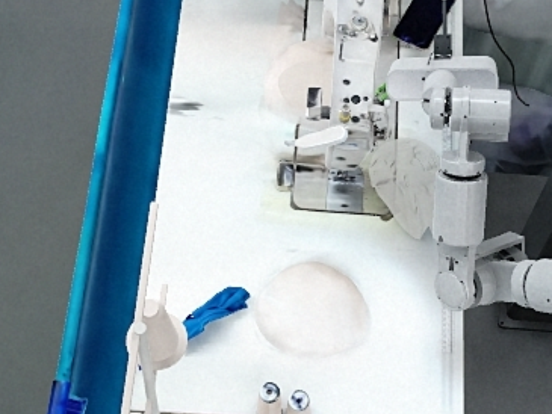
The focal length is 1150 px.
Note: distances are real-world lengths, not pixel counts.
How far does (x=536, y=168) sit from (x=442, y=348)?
102.4 centimetres

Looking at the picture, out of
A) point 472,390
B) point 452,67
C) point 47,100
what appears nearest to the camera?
point 452,67

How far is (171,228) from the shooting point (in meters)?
2.011

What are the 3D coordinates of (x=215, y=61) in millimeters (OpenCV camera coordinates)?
(-115, -276, 2159)

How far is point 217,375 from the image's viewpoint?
1.899 meters

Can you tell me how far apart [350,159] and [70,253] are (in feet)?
3.614

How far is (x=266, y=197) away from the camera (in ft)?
6.692

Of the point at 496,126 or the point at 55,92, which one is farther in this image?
the point at 55,92

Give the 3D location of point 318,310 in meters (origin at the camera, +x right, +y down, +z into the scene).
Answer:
(0.070, 0.171, 1.908)

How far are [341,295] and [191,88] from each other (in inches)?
19.78

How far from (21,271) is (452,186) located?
4.968 ft

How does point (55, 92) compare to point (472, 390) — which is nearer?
point (472, 390)

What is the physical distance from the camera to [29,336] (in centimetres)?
272.4

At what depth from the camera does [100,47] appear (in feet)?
10.087

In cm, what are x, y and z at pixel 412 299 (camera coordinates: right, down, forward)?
(23.2, 15.8, 196.1)

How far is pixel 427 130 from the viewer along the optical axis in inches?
82.74

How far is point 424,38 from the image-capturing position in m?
2.174

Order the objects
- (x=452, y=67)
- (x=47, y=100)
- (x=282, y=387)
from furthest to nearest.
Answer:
(x=47, y=100), (x=282, y=387), (x=452, y=67)

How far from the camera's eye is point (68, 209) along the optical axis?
286.7cm

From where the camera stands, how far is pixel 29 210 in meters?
2.864

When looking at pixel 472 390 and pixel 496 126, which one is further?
pixel 472 390

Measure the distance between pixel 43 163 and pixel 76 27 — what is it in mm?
422

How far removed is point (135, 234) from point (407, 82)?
0.754m
